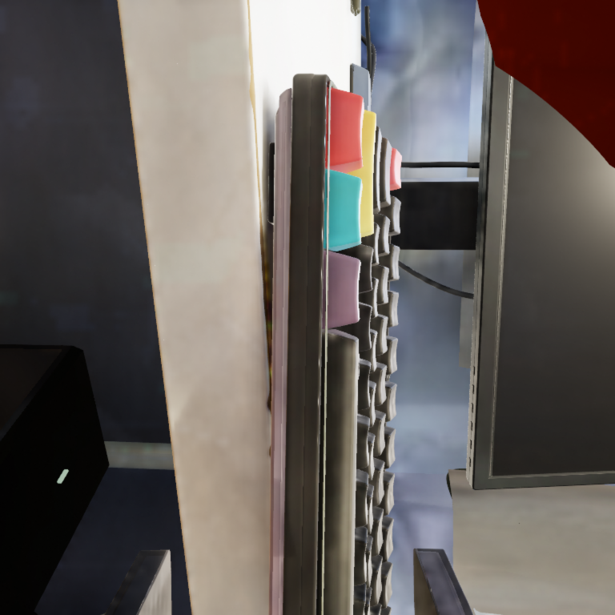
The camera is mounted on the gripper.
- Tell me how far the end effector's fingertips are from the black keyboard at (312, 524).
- Estimated at 1.1 inches.
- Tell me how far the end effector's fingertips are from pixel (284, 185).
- Estimated at 4.2 inches.
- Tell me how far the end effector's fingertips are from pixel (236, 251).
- Estimated at 3.6 inches.
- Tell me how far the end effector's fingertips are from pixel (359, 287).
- Estimated at 3.6 inches.
